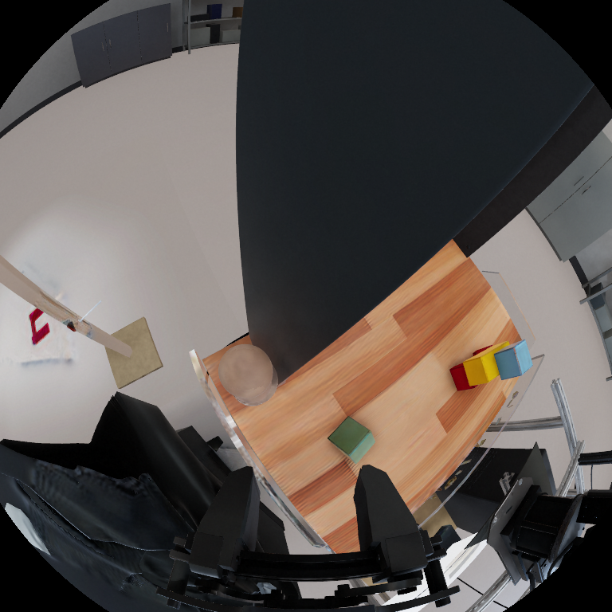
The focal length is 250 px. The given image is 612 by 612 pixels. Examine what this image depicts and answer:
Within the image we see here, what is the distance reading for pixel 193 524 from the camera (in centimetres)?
19.2

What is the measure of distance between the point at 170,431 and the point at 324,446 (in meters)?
0.370

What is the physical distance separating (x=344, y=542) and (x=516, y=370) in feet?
0.775

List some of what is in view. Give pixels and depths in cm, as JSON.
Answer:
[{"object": "yellow block", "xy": [482, 372], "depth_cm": 20.0}, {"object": "green block", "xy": [353, 442], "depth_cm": 19.3}, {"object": "blue cube", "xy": [510, 359], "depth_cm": 18.3}, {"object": "wooden pin", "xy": [241, 378], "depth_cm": 7.8}]

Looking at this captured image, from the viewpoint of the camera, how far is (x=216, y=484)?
1.249 feet

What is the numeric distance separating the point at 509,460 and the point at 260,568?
647mm

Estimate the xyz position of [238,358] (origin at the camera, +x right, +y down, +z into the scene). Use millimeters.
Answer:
(-22, 18, 80)

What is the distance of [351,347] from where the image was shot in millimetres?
244

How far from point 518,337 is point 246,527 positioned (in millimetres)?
433

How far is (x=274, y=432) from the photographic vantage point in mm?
201

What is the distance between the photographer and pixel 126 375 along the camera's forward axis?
0.623 m

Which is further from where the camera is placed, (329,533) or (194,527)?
(194,527)

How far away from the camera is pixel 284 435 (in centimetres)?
20.1

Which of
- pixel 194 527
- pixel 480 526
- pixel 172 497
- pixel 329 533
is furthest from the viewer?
pixel 480 526

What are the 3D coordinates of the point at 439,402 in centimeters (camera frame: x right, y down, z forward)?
(14.8, 10.7, 23.8)

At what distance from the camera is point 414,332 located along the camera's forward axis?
26.4 cm

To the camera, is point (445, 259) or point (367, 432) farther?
point (445, 259)

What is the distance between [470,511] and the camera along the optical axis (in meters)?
0.379
